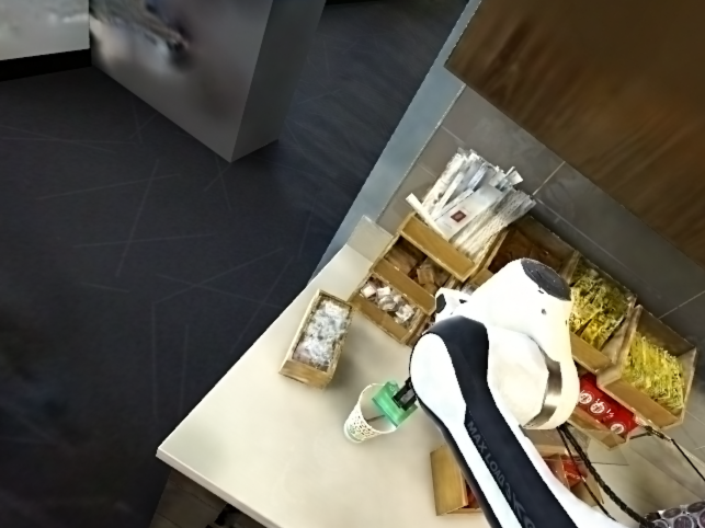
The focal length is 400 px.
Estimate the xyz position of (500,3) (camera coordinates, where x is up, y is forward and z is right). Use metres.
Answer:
(0.253, 0.363, 0.146)

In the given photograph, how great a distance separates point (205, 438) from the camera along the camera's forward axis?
689 millimetres

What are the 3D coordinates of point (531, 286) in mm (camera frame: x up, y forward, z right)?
(-23, 386, 189)

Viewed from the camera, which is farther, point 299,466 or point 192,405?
point 192,405

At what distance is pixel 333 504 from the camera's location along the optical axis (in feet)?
2.257

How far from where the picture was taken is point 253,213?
222.3cm

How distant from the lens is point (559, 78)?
14.55 inches

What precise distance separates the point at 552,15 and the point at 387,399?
0.576 m

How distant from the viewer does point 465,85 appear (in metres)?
0.726

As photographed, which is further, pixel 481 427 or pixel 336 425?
pixel 336 425

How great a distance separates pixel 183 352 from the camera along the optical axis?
1.655m

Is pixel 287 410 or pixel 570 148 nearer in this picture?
pixel 570 148

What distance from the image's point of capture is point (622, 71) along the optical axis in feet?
1.115

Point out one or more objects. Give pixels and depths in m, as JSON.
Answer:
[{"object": "wooden rack", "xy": [674, 416], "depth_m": 0.677}]

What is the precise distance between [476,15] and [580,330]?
2.092 ft

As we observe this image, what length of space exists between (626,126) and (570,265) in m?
0.453

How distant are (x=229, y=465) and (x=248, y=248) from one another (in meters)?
1.476

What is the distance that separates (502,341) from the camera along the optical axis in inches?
14.06
